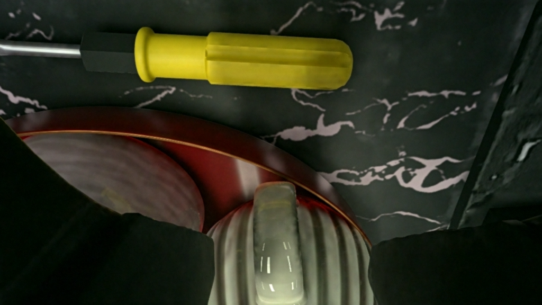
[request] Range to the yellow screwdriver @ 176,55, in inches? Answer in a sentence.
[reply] The camera sees the yellow screwdriver @ 176,55 at a depth of 5.0 inches.
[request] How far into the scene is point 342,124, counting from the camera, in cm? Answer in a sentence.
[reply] Point 342,124 lies at roughly 16.8 centimeters from the camera.
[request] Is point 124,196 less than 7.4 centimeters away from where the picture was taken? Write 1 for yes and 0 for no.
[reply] 0
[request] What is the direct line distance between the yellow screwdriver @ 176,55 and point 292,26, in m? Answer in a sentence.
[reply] The vector from the yellow screwdriver @ 176,55 to point 292,26 has a length of 0.046 meters.
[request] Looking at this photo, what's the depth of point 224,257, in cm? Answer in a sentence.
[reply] From the lens, point 224,257 is about 15.5 centimeters away.
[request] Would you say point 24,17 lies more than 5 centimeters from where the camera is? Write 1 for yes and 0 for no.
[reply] 1
